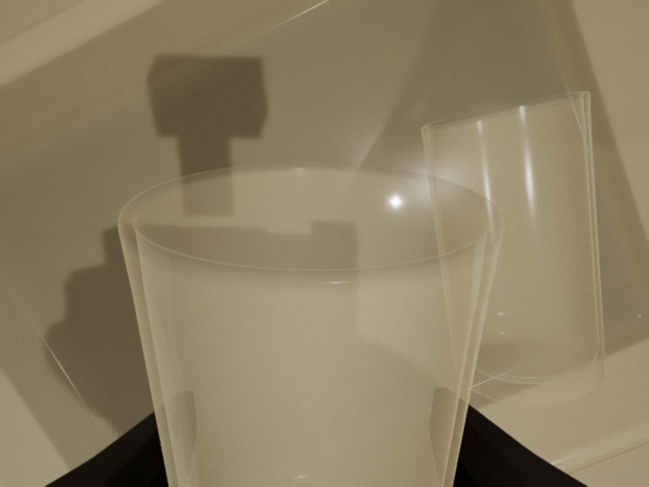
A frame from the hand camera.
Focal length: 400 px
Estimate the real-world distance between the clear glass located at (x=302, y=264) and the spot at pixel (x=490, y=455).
2.4 in
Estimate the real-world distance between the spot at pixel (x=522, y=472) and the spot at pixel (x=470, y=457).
0.7 in
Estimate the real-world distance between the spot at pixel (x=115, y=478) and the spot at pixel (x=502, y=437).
2.7 in
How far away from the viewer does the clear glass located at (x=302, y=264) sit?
4.3 in
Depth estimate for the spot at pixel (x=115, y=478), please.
2.6 in
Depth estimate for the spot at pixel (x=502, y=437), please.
3.0 in
